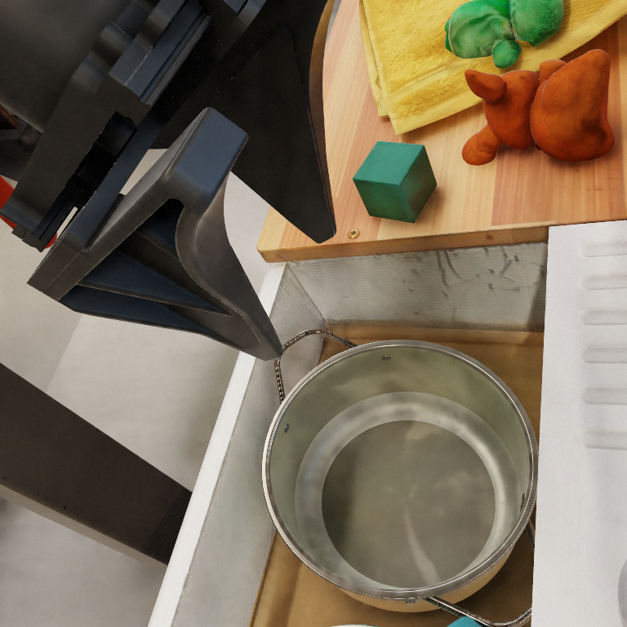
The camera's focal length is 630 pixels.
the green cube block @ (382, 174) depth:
32.4 cm
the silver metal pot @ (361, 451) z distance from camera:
37.1 cm
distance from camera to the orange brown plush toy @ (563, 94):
29.6 cm
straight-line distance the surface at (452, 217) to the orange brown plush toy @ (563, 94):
7.7 cm
